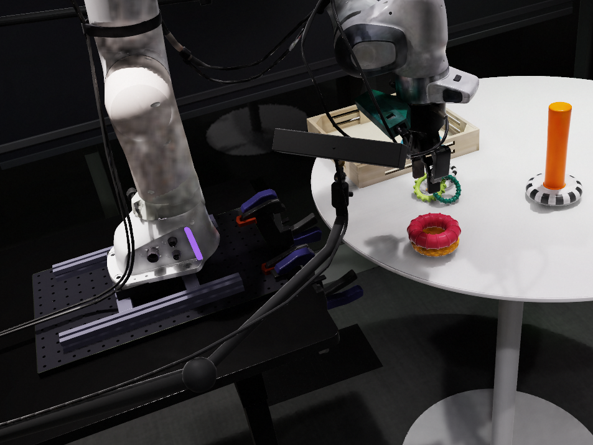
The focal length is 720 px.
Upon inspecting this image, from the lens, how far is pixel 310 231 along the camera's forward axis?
158.6 centimetres

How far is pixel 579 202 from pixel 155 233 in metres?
0.810

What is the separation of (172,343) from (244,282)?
0.582 feet

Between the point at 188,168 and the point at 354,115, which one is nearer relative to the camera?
the point at 188,168

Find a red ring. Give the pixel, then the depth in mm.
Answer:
[426,223], 1319 mm

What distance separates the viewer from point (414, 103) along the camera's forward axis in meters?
1.157

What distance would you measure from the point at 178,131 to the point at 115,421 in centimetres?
47.9

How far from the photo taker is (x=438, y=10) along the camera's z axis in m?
1.082

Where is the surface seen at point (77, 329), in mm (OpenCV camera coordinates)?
(-381, 186, 1249)

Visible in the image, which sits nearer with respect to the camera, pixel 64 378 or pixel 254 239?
pixel 64 378

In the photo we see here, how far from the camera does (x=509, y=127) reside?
1.672m

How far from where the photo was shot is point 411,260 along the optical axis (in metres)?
1.302

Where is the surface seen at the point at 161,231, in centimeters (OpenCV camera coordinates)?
(-24.1, 1.7, 127.8)

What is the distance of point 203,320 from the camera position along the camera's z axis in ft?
4.169

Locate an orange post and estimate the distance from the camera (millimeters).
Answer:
(559,187), 1388 millimeters

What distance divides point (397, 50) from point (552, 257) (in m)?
0.470

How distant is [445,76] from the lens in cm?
114.3

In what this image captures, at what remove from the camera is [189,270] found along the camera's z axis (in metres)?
1.299

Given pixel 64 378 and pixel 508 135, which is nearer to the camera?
pixel 64 378
